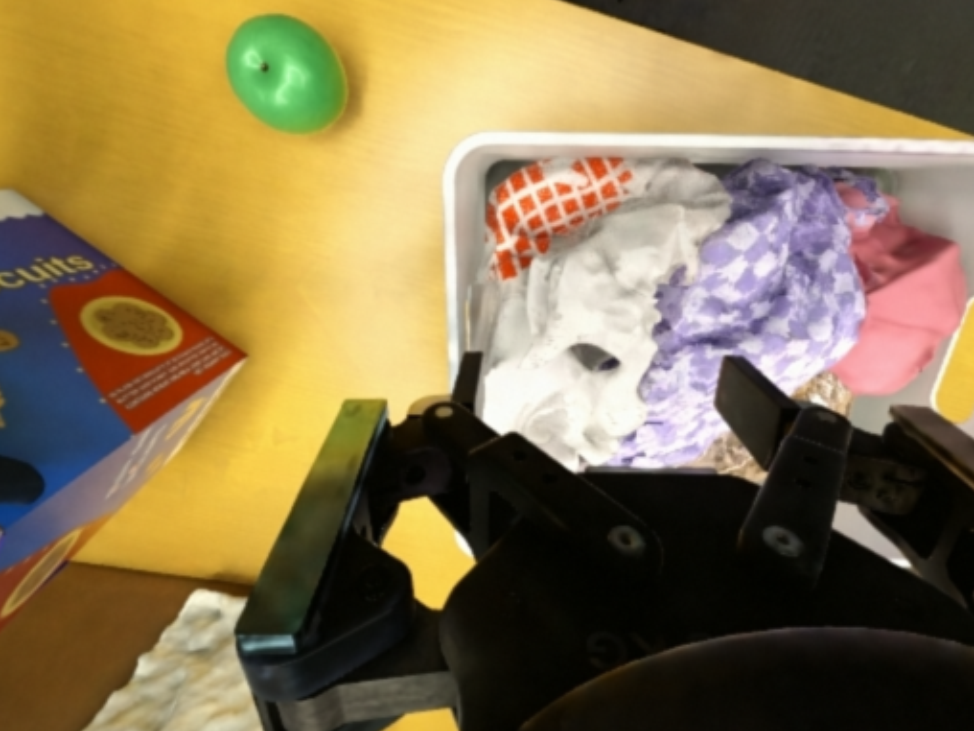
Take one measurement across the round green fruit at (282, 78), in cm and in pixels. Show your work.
Real span ≈ 7.5 cm
Edges: (249, 112), (323, 37)
Apparent span = √((323 − 249)² + (112 − 37)²) = 105 px
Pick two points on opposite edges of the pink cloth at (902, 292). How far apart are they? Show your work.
Real span ≈ 13.6 cm
Edges: (889, 393), (911, 226)
Apparent span = √((911 − 889)² + (393 − 226)²) = 168 px
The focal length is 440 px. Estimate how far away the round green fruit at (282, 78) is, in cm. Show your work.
Depth = focal length × real span / apparent span = 440 × 7.5 / 105 = 31.4 cm
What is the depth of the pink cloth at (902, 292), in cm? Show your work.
Depth = focal length × real span / apparent span = 440 × 13.6 / 168 = 35.6 cm
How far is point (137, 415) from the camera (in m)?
0.320
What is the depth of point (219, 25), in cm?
34.5
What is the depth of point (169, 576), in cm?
53.8
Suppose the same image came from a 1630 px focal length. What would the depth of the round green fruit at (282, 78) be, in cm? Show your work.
Depth = focal length × real span / apparent span = 1630 × 7.5 / 105 = 116.4 cm
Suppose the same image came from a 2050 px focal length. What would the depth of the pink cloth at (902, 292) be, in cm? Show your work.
Depth = focal length × real span / apparent span = 2050 × 13.6 / 168 = 166.0 cm
